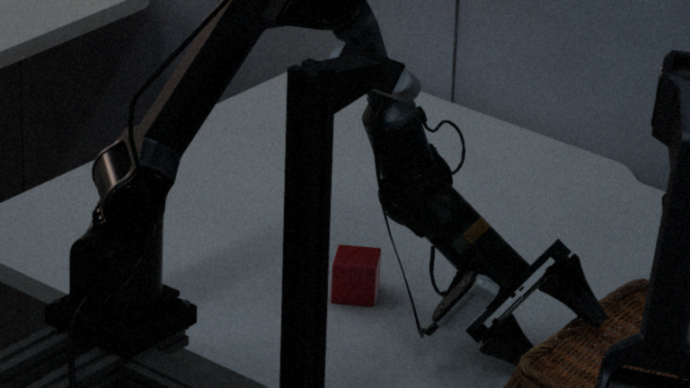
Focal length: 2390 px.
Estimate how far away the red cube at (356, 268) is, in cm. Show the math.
Physical span ≈ 6.7 cm
Opposite edges: (353, 305), (358, 246)
Apparent span = √((358 - 353)² + (305 - 246)²) = 59 px
Distance from the camera = focal length × physical span / apparent span = 2390 × 6.7 / 59 = 271.4 cm
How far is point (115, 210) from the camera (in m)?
2.363
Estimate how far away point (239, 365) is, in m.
2.508
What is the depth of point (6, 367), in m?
2.380
